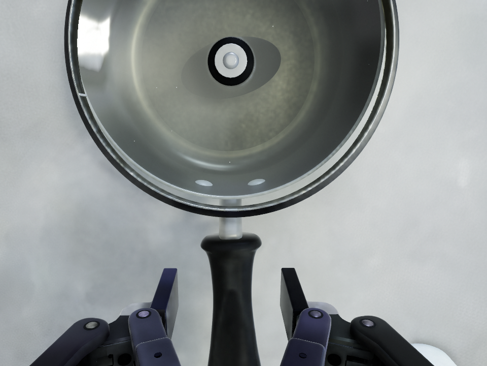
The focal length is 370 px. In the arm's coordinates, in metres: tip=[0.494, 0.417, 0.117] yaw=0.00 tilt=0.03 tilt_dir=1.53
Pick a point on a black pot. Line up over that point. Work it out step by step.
Black pot: at (237, 323)
Spot straight below the gripper: (228, 268)
Offset right in the picture ≈ 0.005 m
Offset up in the picture ≈ -0.027 m
Picture right, in the arm's axes = (cos(yaw), sin(yaw)) = (cos(0.00), sin(0.00)) = (1.000, 0.000)
Picture up, in the arm's axes = (-sin(yaw), cos(yaw)) = (0.000, 1.000)
Move = offset right · picture right + offset up · picture up = 0.005 · (1.000, 0.000) + (-0.027) · (0.000, 1.000) = (0.005, -0.027) m
New position = tip + move = (0.494, 0.417) + (0.005, -0.027) = (0.499, 0.390) m
Distance to move = √(0.005² + (-0.027)²) = 0.027 m
Lined up before the move (within 0.02 m)? 0.027 ≥ 0.02, so no
